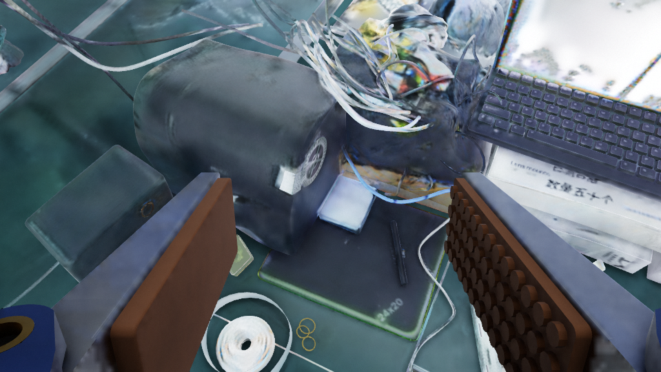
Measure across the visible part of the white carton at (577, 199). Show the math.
Real size ≈ 6.3 cm
Edge pixels: (570, 220), (585, 177)
Size in the image = √((585 - 570)² + (220 - 177)²) = 46 px
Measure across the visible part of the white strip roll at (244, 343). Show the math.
Real size ≈ 7.5 cm
Edge pixels: (216, 343), (274, 343)
Size in the image = 274 - 216 = 58 px
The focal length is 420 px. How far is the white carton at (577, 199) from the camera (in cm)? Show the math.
Distance = focal length · real size / size in the image = 420 · 6.3 / 46 = 57.5 cm
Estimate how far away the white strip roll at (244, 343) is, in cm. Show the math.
Distance = focal length · real size / size in the image = 420 · 7.5 / 58 = 54.3 cm
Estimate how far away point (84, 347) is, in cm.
4.6
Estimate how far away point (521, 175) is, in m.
0.58
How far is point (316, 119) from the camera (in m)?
0.52
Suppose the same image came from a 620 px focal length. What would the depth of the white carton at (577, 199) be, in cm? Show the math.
Distance = focal length · real size / size in the image = 620 · 6.3 / 46 = 84.9 cm
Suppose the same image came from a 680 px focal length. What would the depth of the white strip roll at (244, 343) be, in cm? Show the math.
Distance = focal length · real size / size in the image = 680 · 7.5 / 58 = 87.9 cm
